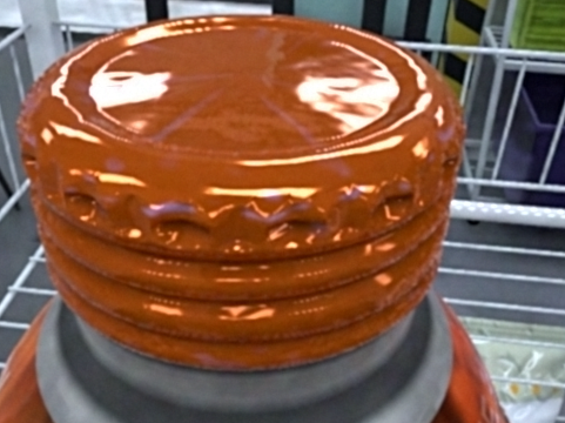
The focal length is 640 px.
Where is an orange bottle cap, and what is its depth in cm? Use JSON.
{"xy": [262, 207], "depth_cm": 4.0}
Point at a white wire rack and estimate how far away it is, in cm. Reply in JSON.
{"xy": [39, 5], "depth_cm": 32.4}
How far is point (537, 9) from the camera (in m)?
1.58
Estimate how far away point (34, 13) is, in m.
0.33
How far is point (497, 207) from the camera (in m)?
0.37
